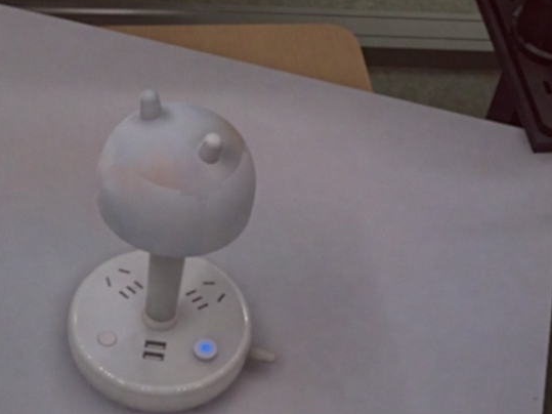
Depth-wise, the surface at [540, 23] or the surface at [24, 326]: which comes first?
the surface at [24, 326]
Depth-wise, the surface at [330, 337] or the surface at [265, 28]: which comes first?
the surface at [330, 337]
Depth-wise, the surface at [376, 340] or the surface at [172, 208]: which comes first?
the surface at [172, 208]
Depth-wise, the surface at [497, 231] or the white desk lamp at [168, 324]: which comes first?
the white desk lamp at [168, 324]
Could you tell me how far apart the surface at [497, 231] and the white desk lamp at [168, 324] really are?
270 mm
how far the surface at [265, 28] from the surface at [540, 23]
226 mm
